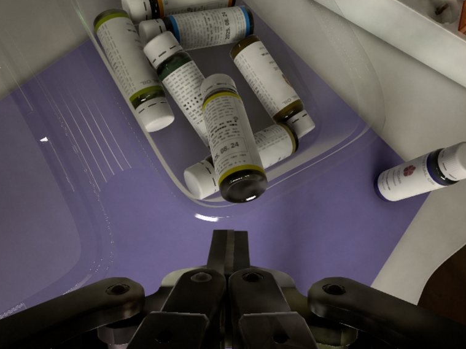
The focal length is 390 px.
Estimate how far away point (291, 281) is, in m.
0.106
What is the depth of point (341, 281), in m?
0.092
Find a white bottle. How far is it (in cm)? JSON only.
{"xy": [236, 157], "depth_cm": 18.5}
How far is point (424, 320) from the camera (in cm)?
7.6
